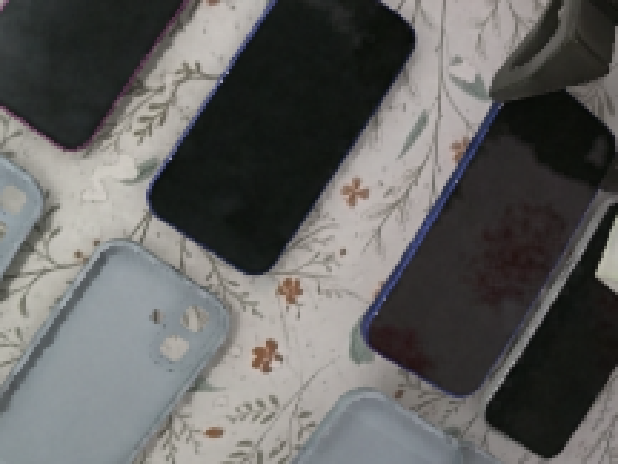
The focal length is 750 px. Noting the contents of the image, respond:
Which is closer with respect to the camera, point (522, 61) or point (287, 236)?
point (522, 61)

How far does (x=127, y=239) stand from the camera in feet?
1.118

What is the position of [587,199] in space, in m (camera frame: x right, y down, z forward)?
(0.135, -0.014, 0.344)

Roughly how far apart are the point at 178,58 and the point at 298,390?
0.178m

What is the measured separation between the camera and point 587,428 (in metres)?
0.436

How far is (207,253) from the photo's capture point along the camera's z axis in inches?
14.12

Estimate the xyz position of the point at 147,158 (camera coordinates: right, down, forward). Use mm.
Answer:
(-76, -34, 344)

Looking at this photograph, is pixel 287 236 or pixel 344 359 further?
pixel 344 359

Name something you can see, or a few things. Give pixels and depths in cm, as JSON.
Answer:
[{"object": "black phone", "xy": [476, 284], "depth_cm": 33.5}]

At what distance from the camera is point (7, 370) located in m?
0.343

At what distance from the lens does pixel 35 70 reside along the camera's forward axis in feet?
1.039

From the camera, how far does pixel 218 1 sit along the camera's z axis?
34.1cm

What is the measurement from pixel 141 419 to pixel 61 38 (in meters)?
0.190

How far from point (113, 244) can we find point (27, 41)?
102 mm

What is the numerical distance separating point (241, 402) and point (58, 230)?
4.99 inches

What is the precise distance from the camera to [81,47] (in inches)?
12.60

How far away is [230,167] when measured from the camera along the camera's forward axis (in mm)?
347

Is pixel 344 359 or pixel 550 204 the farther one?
pixel 344 359
